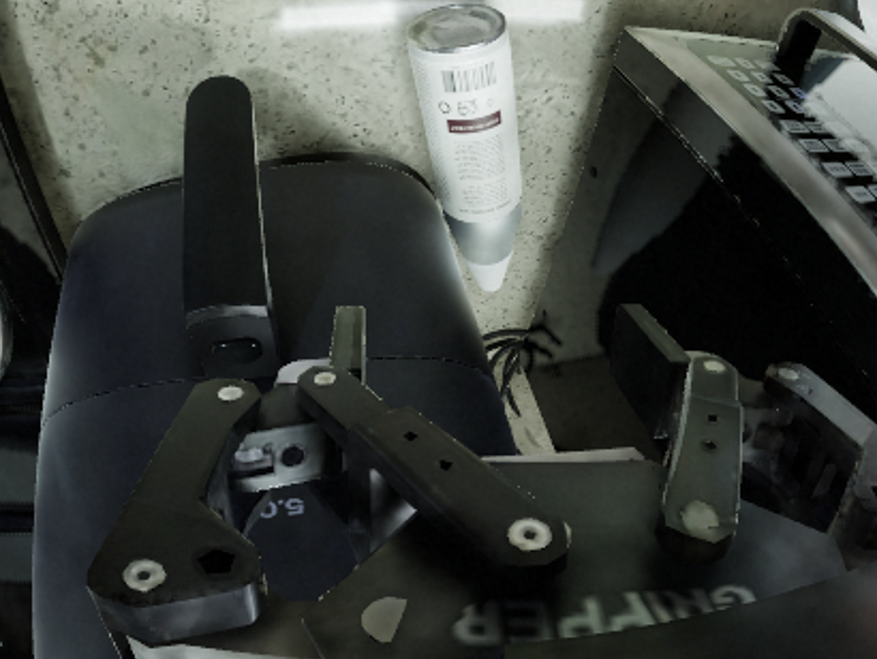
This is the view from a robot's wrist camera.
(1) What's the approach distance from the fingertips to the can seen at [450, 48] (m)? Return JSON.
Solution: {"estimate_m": 0.135}
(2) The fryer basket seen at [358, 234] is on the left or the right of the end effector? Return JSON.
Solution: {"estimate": "left"}
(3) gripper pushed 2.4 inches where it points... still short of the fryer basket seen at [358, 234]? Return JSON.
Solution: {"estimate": true}
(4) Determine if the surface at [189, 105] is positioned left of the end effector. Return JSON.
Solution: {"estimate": true}
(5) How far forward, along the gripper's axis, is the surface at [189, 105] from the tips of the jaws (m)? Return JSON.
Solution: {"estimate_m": 0.123}
